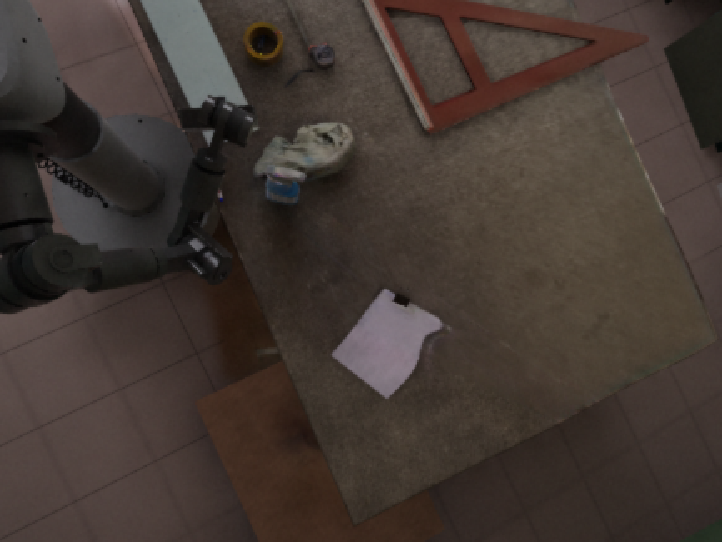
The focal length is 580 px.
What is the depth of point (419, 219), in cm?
164.7
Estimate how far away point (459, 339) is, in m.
1.644
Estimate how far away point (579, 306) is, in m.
1.726
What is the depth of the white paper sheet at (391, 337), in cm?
160.6
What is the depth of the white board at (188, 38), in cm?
155.4
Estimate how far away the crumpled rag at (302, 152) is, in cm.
156.6
